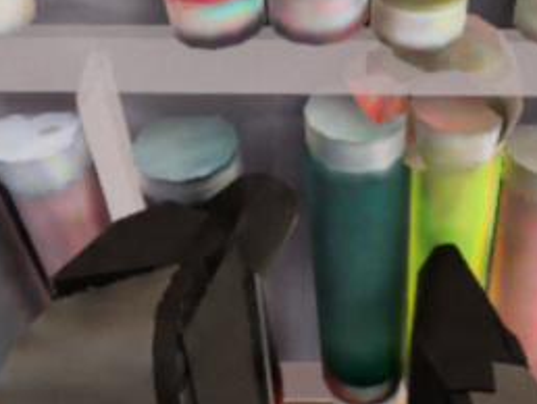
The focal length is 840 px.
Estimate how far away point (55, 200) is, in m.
0.12
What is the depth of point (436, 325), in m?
0.11
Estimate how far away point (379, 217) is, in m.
0.12
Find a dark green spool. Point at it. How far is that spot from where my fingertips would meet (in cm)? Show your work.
Where the fingertips would meet: at (352, 282), depth ≈ 13.4 cm
Dark green spool: at (352, 146), depth ≈ 11.0 cm
Forward = object depth - fingertip depth = 11.0 - 13.4 = -2.4 cm
Right of the fingertips ≈ 0.0 cm
Down from the fingertips ≈ -1.8 cm
Straight-line distance = sqrt(forward^2 + right^2 + down^2) = sqrt((-2.4)^2 + 0.0^2 + (-1.8)^2) = 3.0 cm
